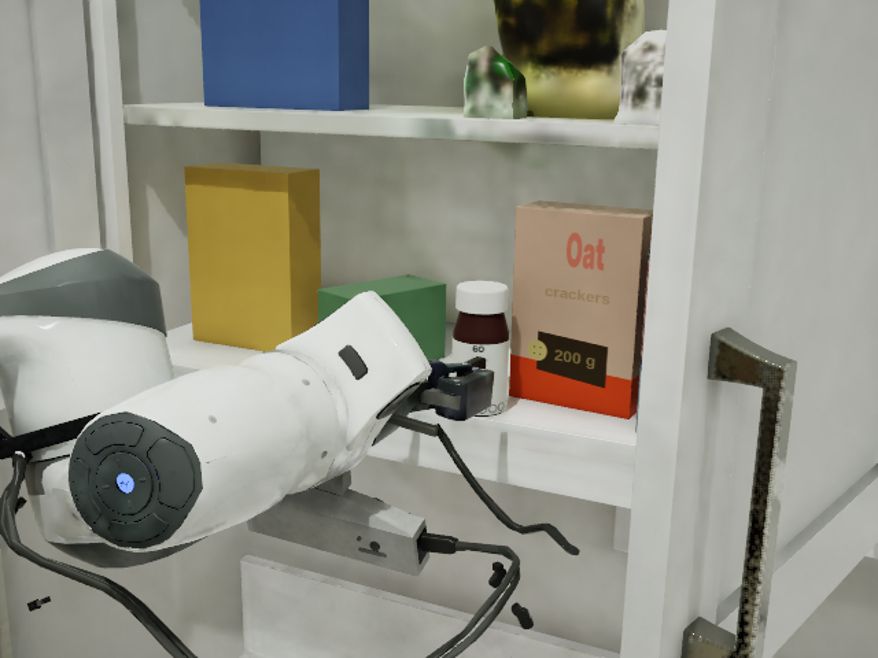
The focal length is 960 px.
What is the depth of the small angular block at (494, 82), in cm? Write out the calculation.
Real span ≈ 5.3 cm
Edge pixels: (463, 82), (525, 82)
Span in pixels = 525 − 463 = 62 px
Depth = focal length × real span / span in pixels = 960 × 5.3 / 62 = 82.1 cm
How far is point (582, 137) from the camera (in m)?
0.763
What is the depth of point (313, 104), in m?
0.922
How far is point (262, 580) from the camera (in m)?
1.369
